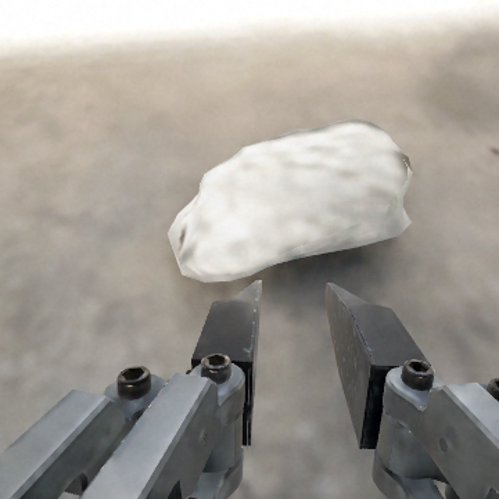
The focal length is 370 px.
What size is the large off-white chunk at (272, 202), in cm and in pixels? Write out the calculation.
Actual span ≈ 15.7 cm
Opposite edges: (169, 230), (410, 166)
Span in pixels = sqrt((410 - 169)^2 + (230 - 166)^2) = 249 px
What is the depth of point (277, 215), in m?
0.202
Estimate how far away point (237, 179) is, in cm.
22.4
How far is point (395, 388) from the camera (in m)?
0.062
